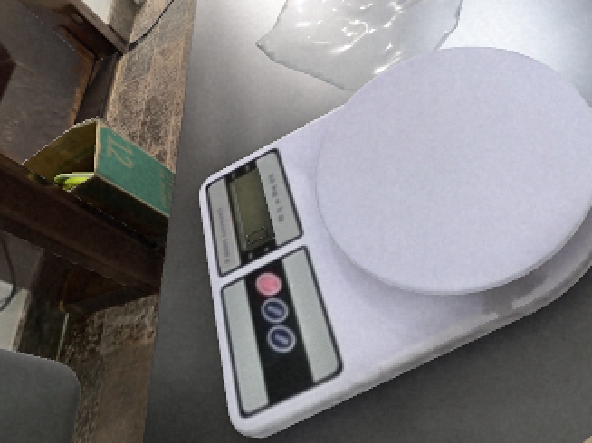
| measured depth of the white digital kitchen scale at pixel [520, 188] | 21 cm |
| proximity winner the spot at pixel [419, 234] vs the spot at pixel [268, 235] | the spot at pixel [419, 234] |
| the spot at pixel [38, 322] distance from lens | 154 cm |
| the spot at pixel [24, 319] distance from viewpoint | 150 cm |
| the spot at pixel [433, 76] camera distance | 25 cm |
| front-most of the spot at pixel [256, 69], the spot at pixel [346, 436] | the spot at pixel [346, 436] |
| d(the spot at pixel [24, 319], the spot at pixel [38, 322]) | 5 cm |
| the white digital kitchen scale at pixel [520, 188] ↔ the spot at pixel [256, 69] distance | 25 cm |
